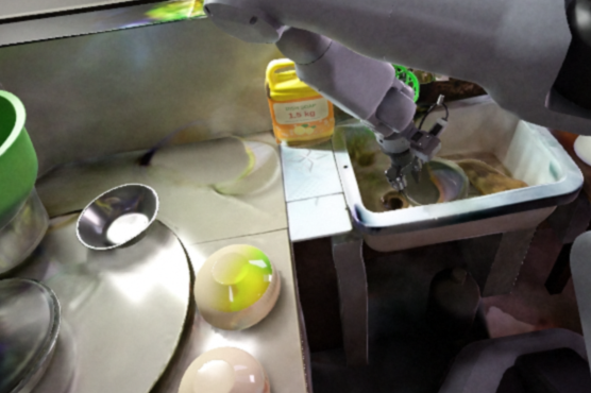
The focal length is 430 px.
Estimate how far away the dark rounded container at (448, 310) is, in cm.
121.4
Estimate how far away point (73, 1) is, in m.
1.104
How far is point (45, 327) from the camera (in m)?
0.664
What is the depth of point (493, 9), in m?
0.361
